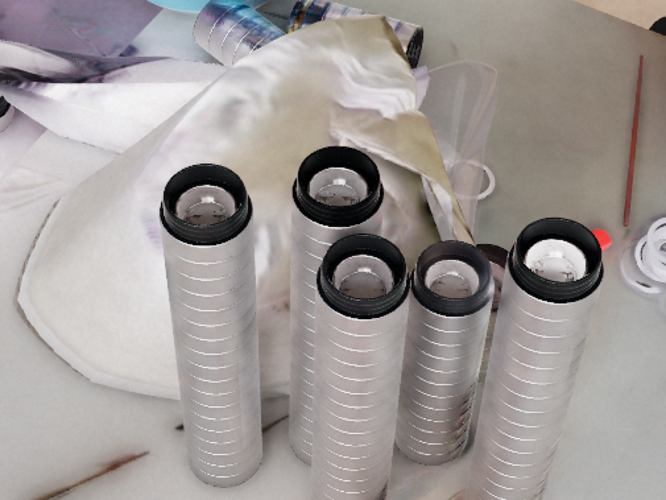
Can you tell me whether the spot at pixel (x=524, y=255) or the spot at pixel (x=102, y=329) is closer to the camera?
spot at pixel (x=524, y=255)
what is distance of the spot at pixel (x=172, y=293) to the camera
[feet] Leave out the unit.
3.6
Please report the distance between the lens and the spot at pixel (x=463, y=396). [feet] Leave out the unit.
4.1
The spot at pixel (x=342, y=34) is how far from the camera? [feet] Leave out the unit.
4.4
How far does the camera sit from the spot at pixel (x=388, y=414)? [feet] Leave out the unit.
3.8
